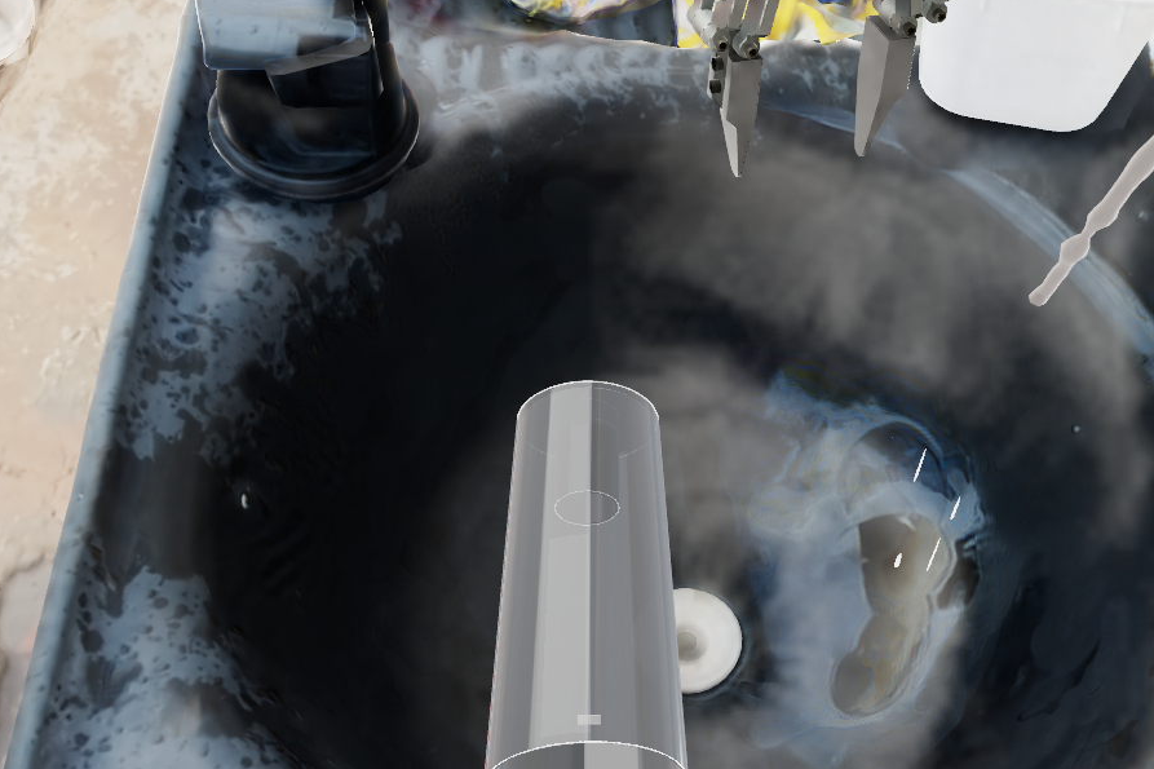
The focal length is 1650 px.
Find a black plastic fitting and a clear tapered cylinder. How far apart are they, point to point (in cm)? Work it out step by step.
Black plastic fitting: pixel (304, 137), depth ≈ 76.7 cm
Clear tapered cylinder: pixel (598, 734), depth ≈ 73.0 cm
Gap in the image plane ≈ 30.2 cm
Depth gap = 76.7 − 73.0 = 3.7 cm
Straight-line distance = √(gap in the image plane² + depth gap²) = √(30.2² + 3.7²) = 30.4 cm
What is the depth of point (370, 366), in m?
0.827
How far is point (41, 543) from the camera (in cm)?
160.8
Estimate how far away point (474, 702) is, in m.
0.833
